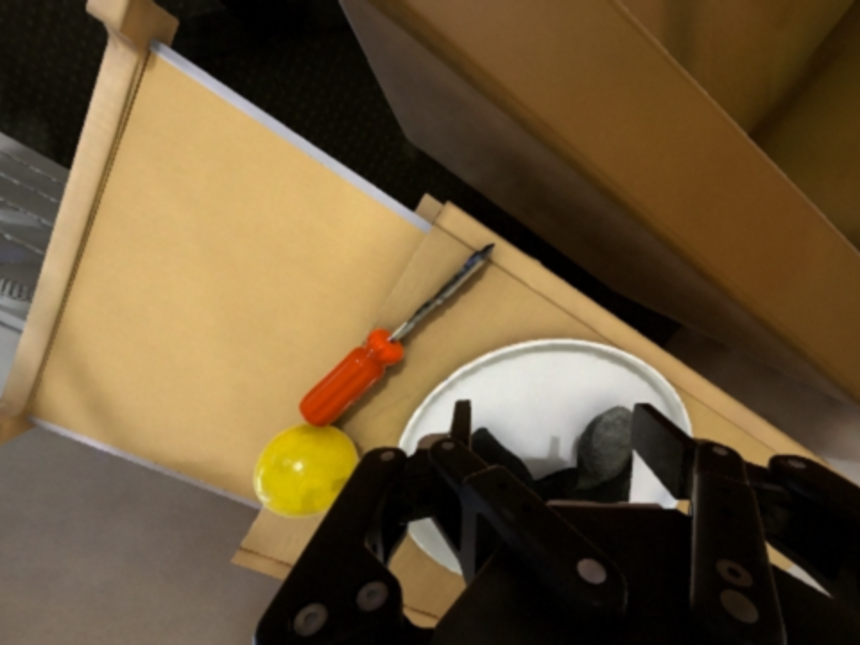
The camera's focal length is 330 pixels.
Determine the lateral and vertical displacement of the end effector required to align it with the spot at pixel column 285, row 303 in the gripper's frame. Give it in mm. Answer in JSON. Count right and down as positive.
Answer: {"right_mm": -200, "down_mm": -37}
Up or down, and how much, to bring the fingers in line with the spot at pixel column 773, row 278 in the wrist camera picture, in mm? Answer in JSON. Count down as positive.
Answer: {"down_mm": -57}
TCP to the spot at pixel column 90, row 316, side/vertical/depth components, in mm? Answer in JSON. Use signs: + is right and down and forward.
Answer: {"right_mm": -357, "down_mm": -28, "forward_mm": 109}
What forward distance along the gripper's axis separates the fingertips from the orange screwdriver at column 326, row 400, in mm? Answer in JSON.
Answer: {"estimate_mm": 72}
